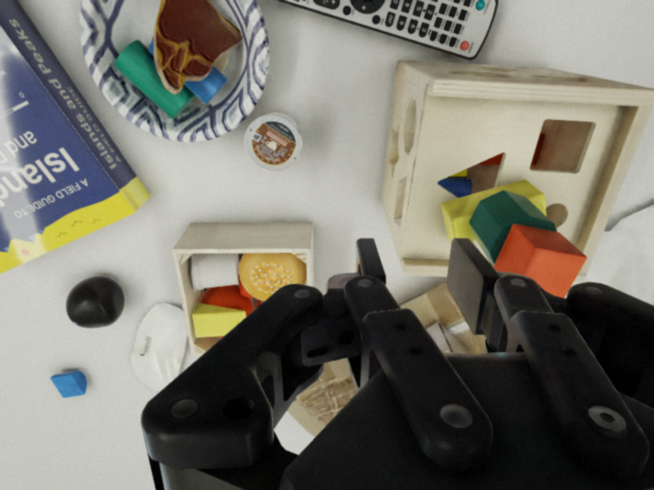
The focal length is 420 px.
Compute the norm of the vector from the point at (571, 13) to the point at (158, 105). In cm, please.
36.3 cm.
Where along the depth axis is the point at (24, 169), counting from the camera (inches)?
14.7 in.
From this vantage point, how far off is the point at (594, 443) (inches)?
2.6 in.
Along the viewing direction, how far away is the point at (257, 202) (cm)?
44.0 cm.
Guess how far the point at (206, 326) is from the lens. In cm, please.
44.0 cm.
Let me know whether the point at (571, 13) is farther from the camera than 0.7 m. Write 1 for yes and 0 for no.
0
